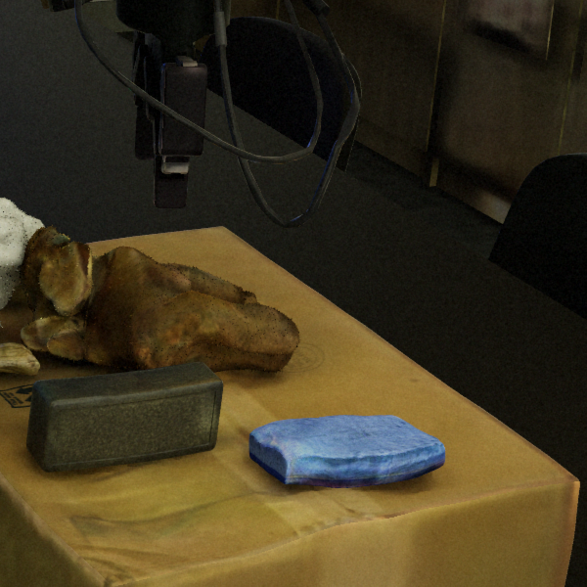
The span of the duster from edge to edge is 5.8 cm.
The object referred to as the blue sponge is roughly 12.4 cm long.
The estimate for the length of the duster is 12.6 cm.
